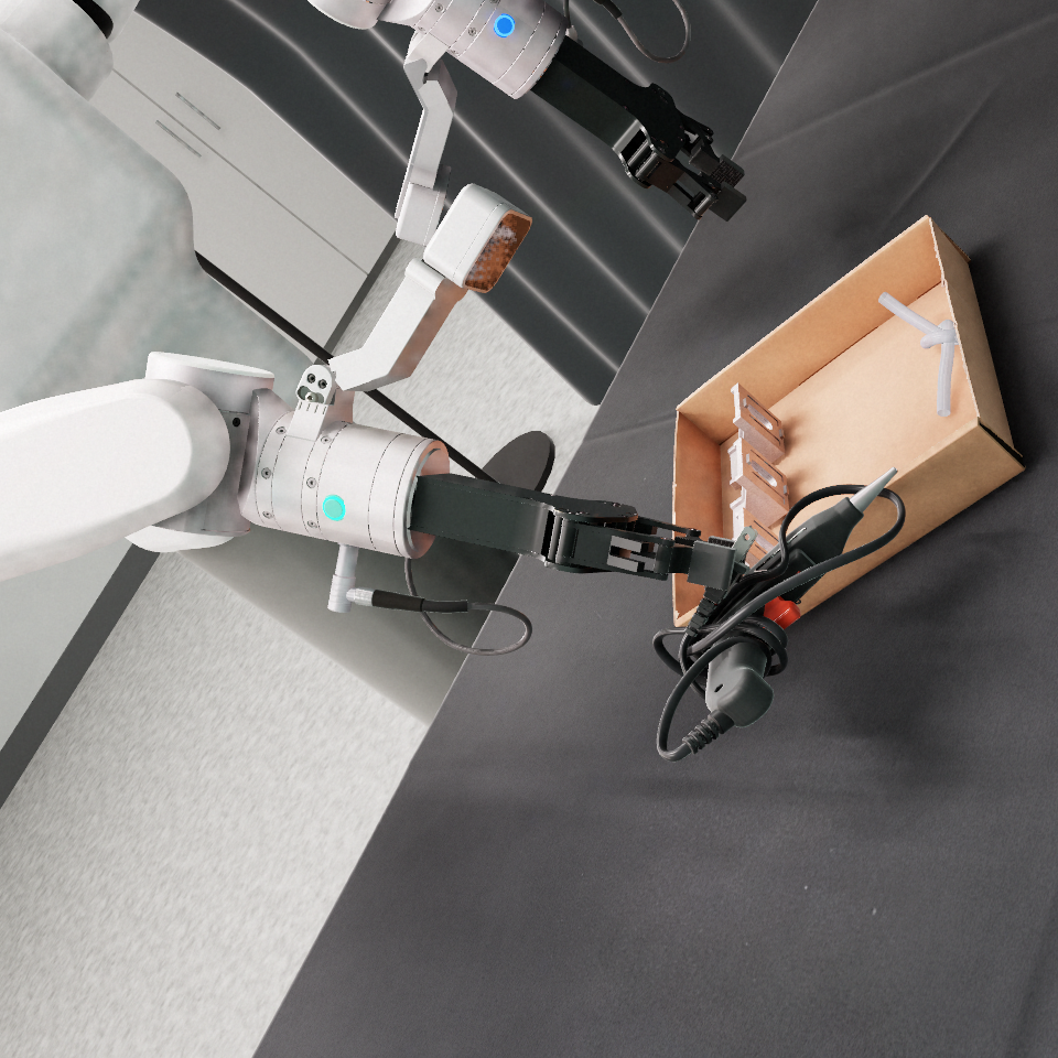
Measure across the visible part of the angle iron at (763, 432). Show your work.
Physical size ≈ 4.1 cm
Opposite edges: (735, 407), (784, 451)
Size in pixels = √((784 − 735)² + (451 − 407)²) = 66 px
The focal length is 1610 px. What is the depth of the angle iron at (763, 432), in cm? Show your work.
Depth = focal length × physical size ÷ size in pixels = 1610 × 4.1 ÷ 66 = 100.0 cm
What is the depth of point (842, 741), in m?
0.775
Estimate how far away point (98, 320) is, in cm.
113.6
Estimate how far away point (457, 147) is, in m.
2.518
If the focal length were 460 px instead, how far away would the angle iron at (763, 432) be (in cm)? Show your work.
Depth = focal length × physical size ÷ size in pixels = 460 × 4.1 ÷ 66 = 28.6 cm
